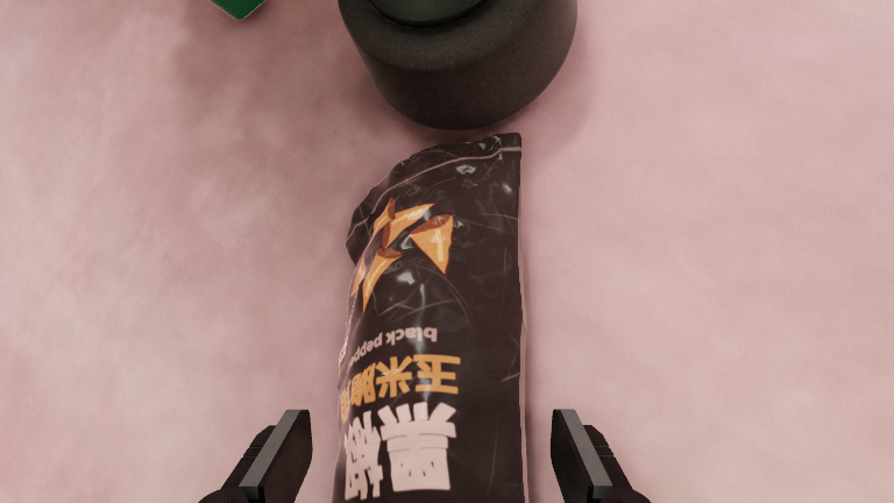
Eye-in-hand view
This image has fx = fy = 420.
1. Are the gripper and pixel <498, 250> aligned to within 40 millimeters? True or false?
false
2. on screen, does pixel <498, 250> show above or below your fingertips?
above
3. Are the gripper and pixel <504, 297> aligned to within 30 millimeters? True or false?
false
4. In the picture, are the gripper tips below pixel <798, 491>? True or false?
false
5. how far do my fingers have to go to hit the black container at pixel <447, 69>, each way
6 millimeters to the right; 125 millimeters up; 24 millimeters forward
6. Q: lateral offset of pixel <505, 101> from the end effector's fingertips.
30 millimeters to the right
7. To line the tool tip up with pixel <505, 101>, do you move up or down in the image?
up
